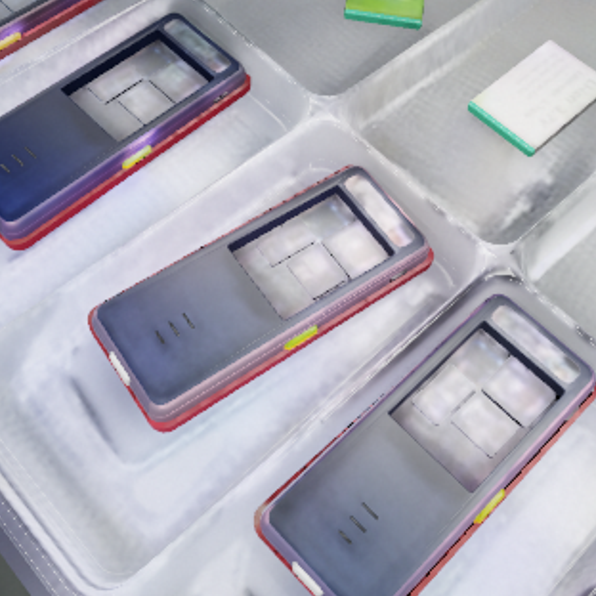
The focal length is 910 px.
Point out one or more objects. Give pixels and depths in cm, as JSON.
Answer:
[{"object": "white battery", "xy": [537, 94], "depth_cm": 37.5}]

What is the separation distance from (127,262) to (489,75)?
7.01 inches

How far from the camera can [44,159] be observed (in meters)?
0.340

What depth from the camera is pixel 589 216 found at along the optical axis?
0.350 metres

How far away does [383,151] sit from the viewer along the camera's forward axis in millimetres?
365

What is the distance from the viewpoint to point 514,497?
0.990 ft

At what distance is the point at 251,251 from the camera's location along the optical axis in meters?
0.334

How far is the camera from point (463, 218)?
35.1cm

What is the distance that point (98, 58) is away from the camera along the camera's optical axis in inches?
14.37

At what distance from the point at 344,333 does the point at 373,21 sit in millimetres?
153

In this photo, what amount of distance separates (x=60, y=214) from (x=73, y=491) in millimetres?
101

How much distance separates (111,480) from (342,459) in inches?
2.94

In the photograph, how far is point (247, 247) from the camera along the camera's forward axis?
13.18 inches

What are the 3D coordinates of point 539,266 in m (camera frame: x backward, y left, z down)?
(-0.341, -0.091, -0.013)

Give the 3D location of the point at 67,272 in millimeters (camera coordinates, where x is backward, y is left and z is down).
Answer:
(-335, 83, -10)
